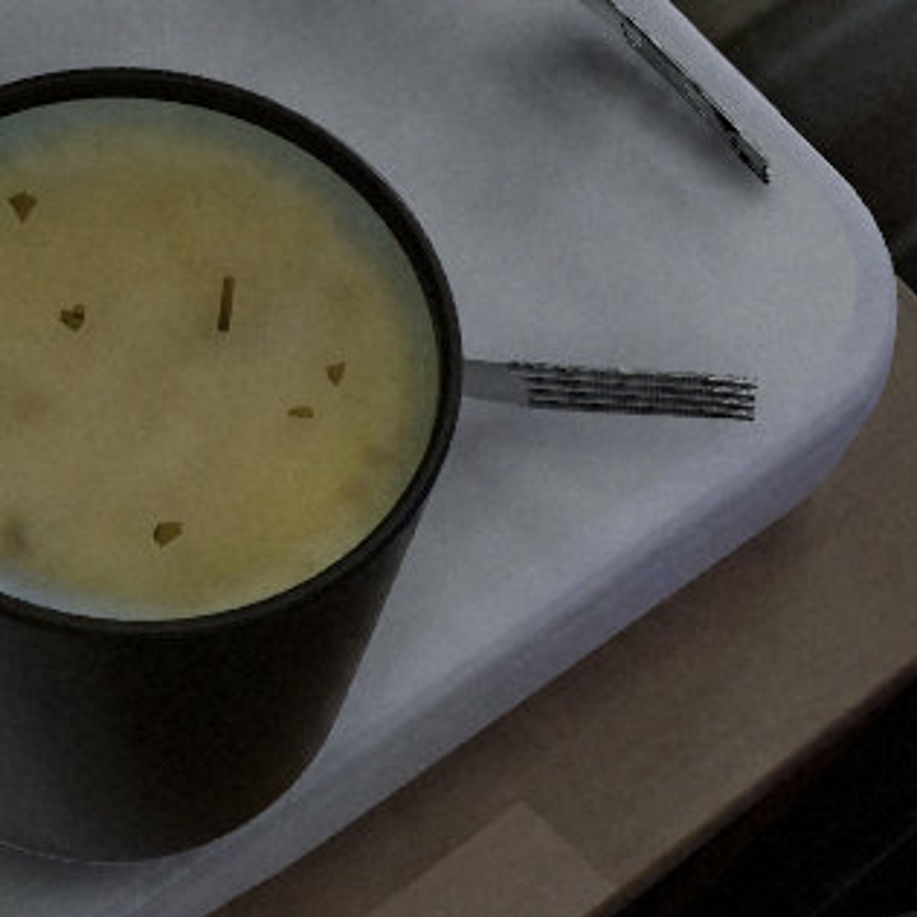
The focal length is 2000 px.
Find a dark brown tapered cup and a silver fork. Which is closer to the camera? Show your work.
Dark brown tapered cup: pixel (123, 378), depth ≈ 26.7 cm
Silver fork: pixel (523, 381), depth ≈ 36.4 cm
Compare the depths: 26.7 < 36.4
Answer: dark brown tapered cup
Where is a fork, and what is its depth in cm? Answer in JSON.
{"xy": [645, 42], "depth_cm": 40.4}
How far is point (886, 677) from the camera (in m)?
0.42
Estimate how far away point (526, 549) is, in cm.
37.1
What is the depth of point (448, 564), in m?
0.37
